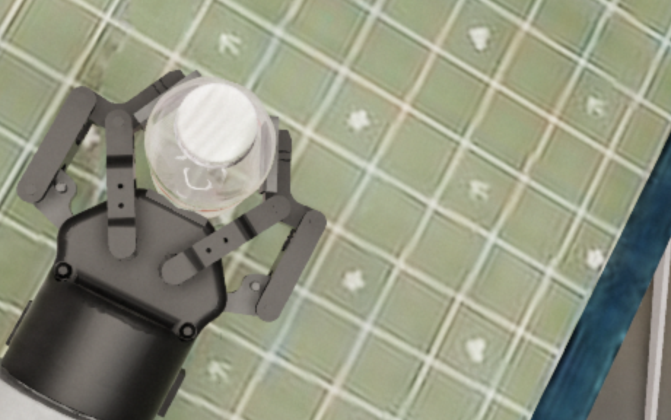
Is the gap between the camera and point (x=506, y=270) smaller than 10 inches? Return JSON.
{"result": false}

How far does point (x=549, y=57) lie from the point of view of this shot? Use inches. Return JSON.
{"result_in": 24.8}

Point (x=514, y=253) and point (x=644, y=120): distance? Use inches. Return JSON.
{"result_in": 5.6}

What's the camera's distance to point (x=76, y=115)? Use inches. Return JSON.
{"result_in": 16.3}

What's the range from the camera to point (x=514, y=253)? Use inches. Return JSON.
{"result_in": 24.3}

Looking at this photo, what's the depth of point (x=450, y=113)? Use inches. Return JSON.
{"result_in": 24.2}

